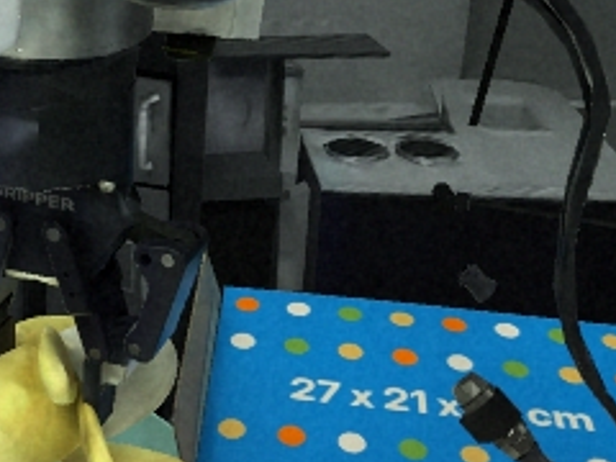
A string stretched from the yellow plush banana toy near (x=50, y=422) to point (x=296, y=401) would measure 24.7 cm.
The distance separating point (x=85, y=3) and point (x=255, y=129) is roughly 208.1 cm.
Measured from the camera, the closer of the yellow plush banana toy near (x=50, y=422) and point (x=345, y=42) is the yellow plush banana toy near (x=50, y=422).
Of point (x=132, y=65) and point (x=255, y=129), the one farther from the camera is point (x=255, y=129).
Of point (x=188, y=211) and point (x=85, y=3), the one in front from the camera's view is point (x=85, y=3).
The z-distance from the camera to point (x=604, y=453) is 75.7 cm.
Along the camera's viewing axis, point (x=296, y=401) is 77.1 cm out.
